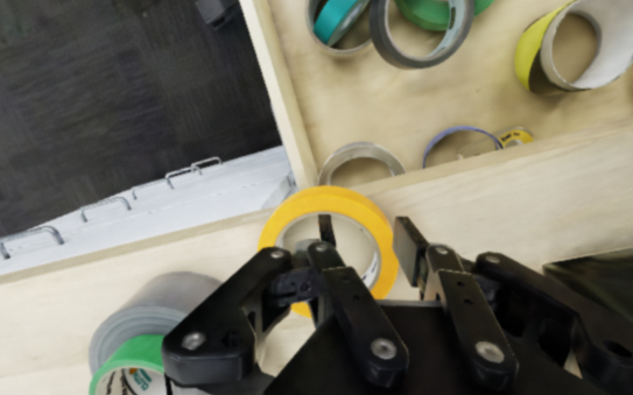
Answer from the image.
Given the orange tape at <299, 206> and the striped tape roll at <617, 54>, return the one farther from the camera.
the striped tape roll
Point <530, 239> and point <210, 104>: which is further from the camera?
point <210, 104>
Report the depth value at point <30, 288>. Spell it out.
two hundred ninety-two millimetres
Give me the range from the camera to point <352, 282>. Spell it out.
ninety-five millimetres
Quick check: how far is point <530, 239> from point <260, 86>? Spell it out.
one thousand two millimetres
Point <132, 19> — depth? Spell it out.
one thousand twenty-three millimetres
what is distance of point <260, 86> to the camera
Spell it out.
one thousand fifty-three millimetres
